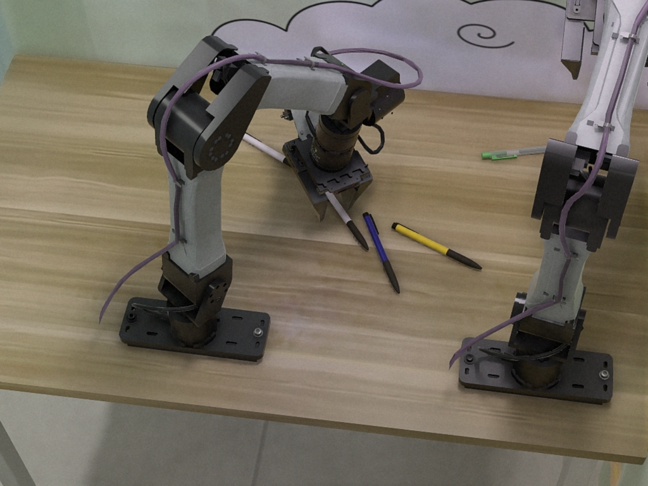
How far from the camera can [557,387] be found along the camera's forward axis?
1.50 metres

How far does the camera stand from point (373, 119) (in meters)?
1.53

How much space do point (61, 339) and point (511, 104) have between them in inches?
30.78

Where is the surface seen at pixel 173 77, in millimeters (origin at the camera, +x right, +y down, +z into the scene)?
(-167, -184, 1276)

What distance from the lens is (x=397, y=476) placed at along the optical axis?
224.2 cm

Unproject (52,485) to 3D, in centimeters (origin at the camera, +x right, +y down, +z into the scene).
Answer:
(-53.3, 47.5, 224.6)

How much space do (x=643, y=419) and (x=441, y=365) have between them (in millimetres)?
270

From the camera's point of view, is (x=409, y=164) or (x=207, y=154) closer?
(x=207, y=154)

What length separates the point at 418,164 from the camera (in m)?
1.74

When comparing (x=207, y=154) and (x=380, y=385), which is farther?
(x=380, y=385)

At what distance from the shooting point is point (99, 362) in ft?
5.10

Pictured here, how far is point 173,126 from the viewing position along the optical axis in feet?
4.14

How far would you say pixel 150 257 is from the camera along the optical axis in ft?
4.74

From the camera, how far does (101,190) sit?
172.7cm

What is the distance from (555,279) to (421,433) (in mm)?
306

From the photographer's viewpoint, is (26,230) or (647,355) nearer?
(647,355)

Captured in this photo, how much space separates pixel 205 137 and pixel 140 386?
1.439ft
